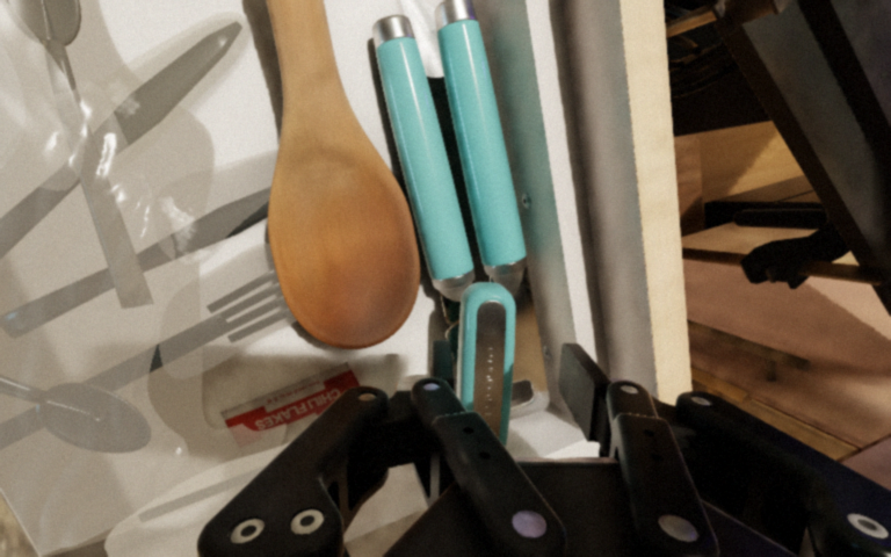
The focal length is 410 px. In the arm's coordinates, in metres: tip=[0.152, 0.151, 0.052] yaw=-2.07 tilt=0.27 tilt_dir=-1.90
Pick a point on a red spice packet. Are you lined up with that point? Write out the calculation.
Red spice packet: pixel (317, 393)
Going straight down, the gripper lands at: (488, 348)
Gap right in the picture ≈ -0.077 m
Gap up in the picture ≈ -0.035 m
Picture right, in the arm's axes = (cos(yaw), sin(yaw)) = (cos(-2.07), sin(-2.07)) = (-0.479, -0.878)
Picture up, in the arm's axes = (-sin(yaw), cos(yaw)) = (0.878, -0.479)
Move = gap right × picture right + gap up × picture up = -0.077 × (-0.479, -0.878) + (-0.035) × (0.878, -0.479) = (0.006, 0.084) m
Goal = tip + move = (0.152, 0.151) + (0.006, 0.084) = (0.158, 0.235) m
Length of the move = √(0.006² + 0.084²) = 0.084 m
Lined up (within 0.02 m)? 0.084 ≥ 0.02, so no
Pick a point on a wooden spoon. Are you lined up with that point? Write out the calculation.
Wooden spoon: pixel (337, 231)
Going straight down, the gripper lands at: (488, 348)
Gap right in the picture ≈ -0.065 m
Gap up in the picture ≈ 0.050 m
Picture right, in the arm's axes = (cos(yaw), sin(yaw)) = (cos(-2.07), sin(-2.07)) = (-0.479, -0.878)
Picture up, in the arm's axes = (-sin(yaw), cos(yaw)) = (0.878, -0.479)
Move = gap right × picture right + gap up × picture up = -0.065 × (-0.479, -0.878) + 0.050 × (0.878, -0.479) = (0.075, 0.033) m
Goal = tip + move = (0.152, 0.151) + (0.075, 0.033) = (0.227, 0.184) m
Length of the move = √(0.075² + 0.033²) = 0.082 m
Lined up (within 0.02 m)? 0.082 ≥ 0.02, so no
